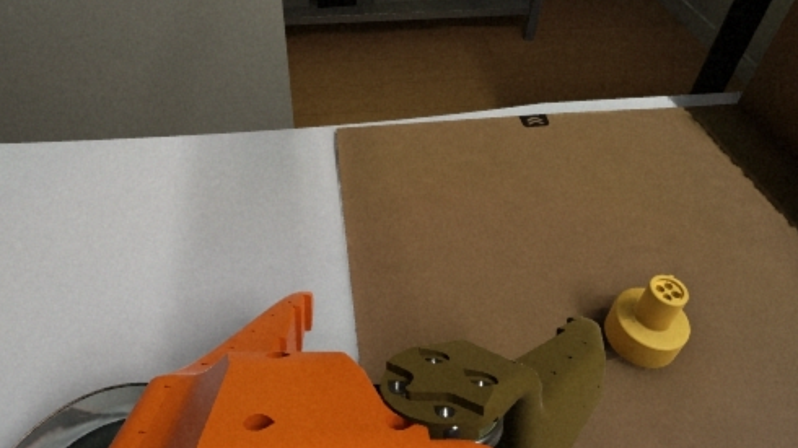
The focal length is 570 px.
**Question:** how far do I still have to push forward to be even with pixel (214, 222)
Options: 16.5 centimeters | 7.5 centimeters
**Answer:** 7.5 centimeters

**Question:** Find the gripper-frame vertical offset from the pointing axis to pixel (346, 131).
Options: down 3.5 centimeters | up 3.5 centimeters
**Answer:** up 3.5 centimeters

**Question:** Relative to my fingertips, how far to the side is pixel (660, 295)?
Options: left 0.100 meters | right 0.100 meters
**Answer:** right 0.100 meters

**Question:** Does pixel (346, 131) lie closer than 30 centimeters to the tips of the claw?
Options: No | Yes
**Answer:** Yes

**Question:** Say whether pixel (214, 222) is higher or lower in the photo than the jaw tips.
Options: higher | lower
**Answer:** higher

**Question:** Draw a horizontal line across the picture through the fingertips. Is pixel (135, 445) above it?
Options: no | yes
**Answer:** no

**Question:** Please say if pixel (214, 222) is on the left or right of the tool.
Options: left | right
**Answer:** left

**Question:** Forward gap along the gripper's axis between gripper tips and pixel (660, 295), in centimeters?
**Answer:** 0.8 centimeters

